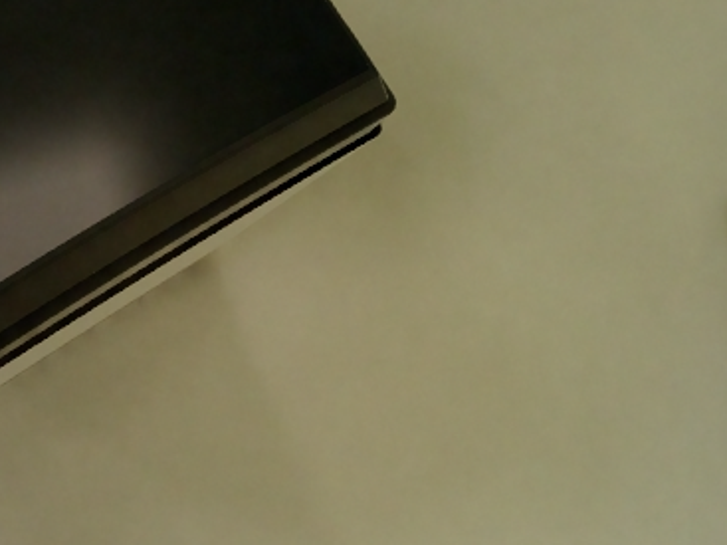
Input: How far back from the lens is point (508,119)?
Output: Approx. 381 mm.
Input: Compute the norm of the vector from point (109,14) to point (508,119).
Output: Approx. 281 mm.
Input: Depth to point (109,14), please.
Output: Approx. 127 mm.
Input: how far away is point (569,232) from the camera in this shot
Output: Approx. 384 mm.
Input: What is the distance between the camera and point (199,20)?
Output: Approx. 133 mm.
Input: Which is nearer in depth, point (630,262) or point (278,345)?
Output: Point (278,345).
